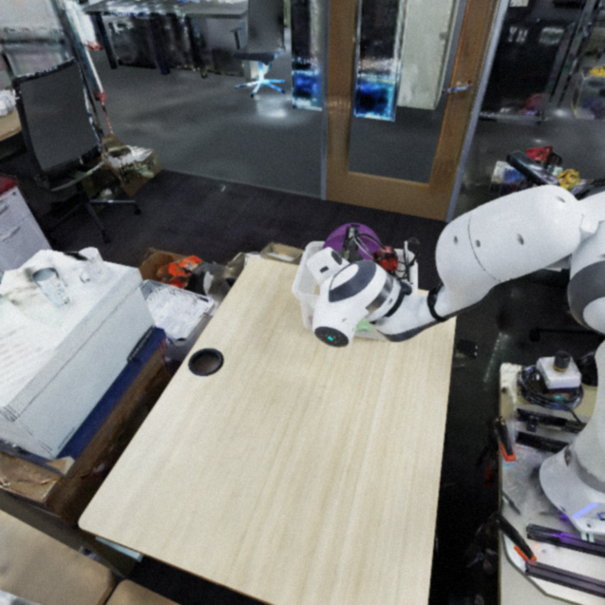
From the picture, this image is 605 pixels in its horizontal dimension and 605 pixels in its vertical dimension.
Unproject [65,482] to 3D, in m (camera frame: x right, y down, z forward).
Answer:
(-0.623, 0.474, 1.134)

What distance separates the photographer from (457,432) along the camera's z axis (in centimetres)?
192.8

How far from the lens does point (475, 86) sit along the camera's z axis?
2.464 m

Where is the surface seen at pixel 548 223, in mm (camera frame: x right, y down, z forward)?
(286, -91, 501)

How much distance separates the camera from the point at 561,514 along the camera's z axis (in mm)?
910

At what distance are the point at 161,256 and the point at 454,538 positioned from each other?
6.921 ft

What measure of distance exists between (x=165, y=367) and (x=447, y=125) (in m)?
2.223

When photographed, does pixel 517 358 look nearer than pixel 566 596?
No

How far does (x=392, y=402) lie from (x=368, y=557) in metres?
0.352

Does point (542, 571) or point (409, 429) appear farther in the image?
point (409, 429)

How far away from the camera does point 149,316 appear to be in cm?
136.0

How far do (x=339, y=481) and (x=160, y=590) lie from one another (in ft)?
3.405

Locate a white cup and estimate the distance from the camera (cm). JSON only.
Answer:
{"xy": [54, 282], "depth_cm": 107.2}

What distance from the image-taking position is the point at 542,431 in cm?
104.7

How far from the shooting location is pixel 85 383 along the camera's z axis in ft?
3.752

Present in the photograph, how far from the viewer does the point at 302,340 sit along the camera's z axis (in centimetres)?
120.0

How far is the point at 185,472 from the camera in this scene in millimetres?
935

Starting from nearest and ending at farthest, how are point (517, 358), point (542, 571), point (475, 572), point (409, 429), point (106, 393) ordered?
point (542, 571)
point (409, 429)
point (106, 393)
point (475, 572)
point (517, 358)
